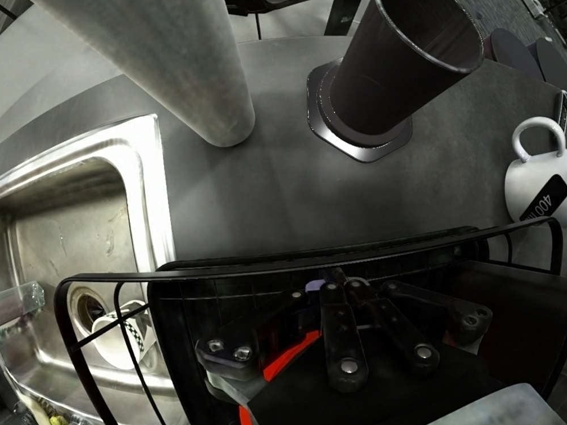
Input: If I'm looking through this camera, how far away is the black drying rack at (x=339, y=261)? Answer in inches.
Output: 3.2 inches
Input: Check whether the clear bottle at (x=18, y=304) lies at a greater depth than the dark grey hollow cylinder at (x=422, y=44). Answer yes or no.
Output: yes
Input: What's the range from the camera to point (x=41, y=165)? Answer in inches.
Output: 7.6 inches
Input: Is point (x=295, y=188) at a shallower depth than point (x=475, y=348)? Answer yes or no.
Output: no
Input: how far apart the clear bottle at (x=18, y=304) and the black drying rack at (x=339, y=261)
Answer in inches.
Output: 21.5 inches
Input: I'd like the distance from the camera to point (x=337, y=230). Answer in inches.
Output: 8.2 inches
Input: Which is nearer in depth, point (x=202, y=414) or point (x=125, y=397)?
Output: point (x=202, y=414)
Input: Point (x=375, y=267) is how far from the camera? Answer in inches.
Output: 7.5 inches
